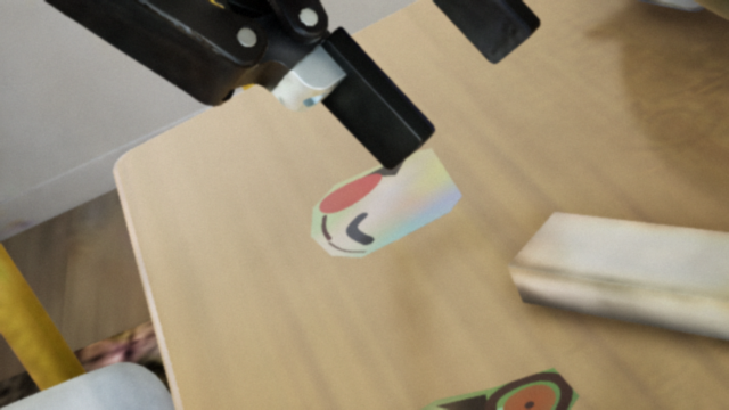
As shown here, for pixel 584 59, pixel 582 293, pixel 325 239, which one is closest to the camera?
pixel 582 293

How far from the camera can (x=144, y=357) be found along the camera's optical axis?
2.30 meters

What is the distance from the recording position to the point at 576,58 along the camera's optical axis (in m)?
0.50

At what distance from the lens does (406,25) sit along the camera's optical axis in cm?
59.0

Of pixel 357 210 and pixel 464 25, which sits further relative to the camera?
pixel 357 210

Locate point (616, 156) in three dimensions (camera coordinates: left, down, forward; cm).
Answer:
(-8.3, -1.6, 43.0)

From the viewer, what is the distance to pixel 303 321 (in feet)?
1.39

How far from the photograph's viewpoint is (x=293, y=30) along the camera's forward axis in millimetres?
334

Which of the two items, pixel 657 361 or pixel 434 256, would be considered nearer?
pixel 657 361

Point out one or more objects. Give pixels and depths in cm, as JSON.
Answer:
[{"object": "whitish block", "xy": [599, 271], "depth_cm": 35.7}]

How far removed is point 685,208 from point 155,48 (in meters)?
0.17

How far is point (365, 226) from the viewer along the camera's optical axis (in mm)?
458

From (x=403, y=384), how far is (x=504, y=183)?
9.7 cm

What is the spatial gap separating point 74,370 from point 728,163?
1451mm

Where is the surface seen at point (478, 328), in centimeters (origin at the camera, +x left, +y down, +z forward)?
(-3.4, 3.6, 38.4)

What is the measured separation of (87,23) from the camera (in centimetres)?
33.5

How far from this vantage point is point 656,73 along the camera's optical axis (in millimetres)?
464

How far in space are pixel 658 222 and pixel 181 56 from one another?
0.504ft
